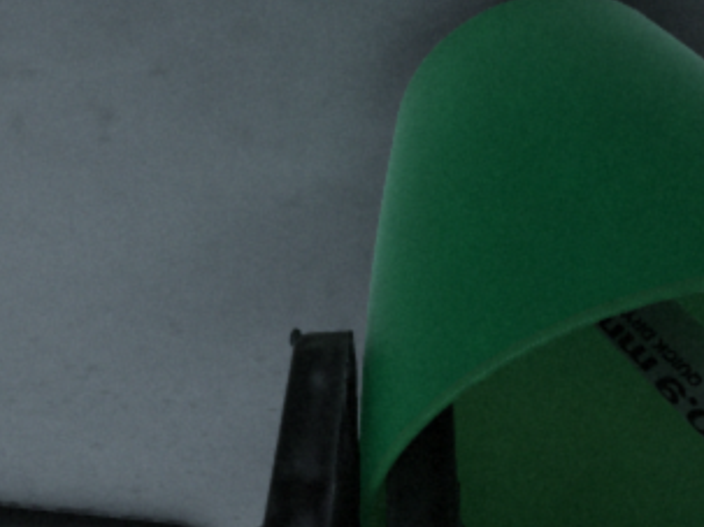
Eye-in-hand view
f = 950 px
Between the pen seen at column 677, row 342 and the spot at pixel column 310, row 191, the object deeper in the scene is the spot at pixel column 310, row 191.
Measured from the camera, the farther of the spot at pixel column 152, row 33 and the spot at pixel column 426, row 388 is the spot at pixel column 152, row 33.
From the viewpoint of this photo, the spot at pixel column 677, row 456 is 15.1 centimeters away.
Of the pair the spot at pixel column 677, row 1 and the spot at pixel column 5, row 516, the one farther out is the spot at pixel column 5, row 516.
